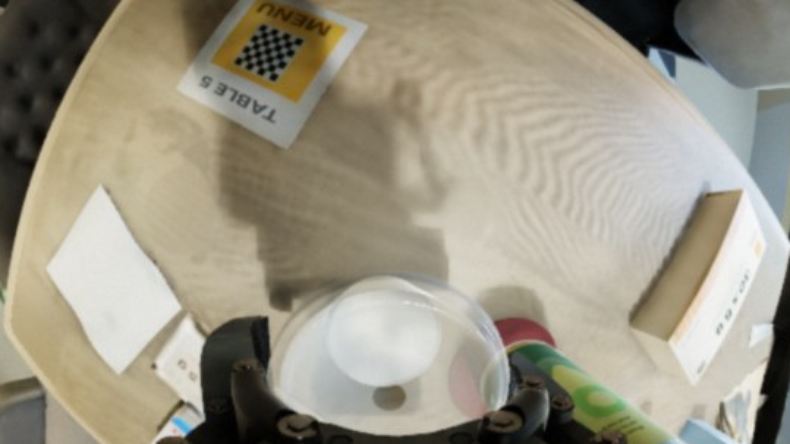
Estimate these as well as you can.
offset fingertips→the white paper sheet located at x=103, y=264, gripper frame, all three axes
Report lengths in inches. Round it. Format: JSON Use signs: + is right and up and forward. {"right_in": -9, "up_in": 1, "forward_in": 3}
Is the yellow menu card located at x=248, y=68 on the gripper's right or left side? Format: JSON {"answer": "left"}
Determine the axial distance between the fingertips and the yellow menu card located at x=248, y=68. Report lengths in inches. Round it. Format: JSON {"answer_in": 3}
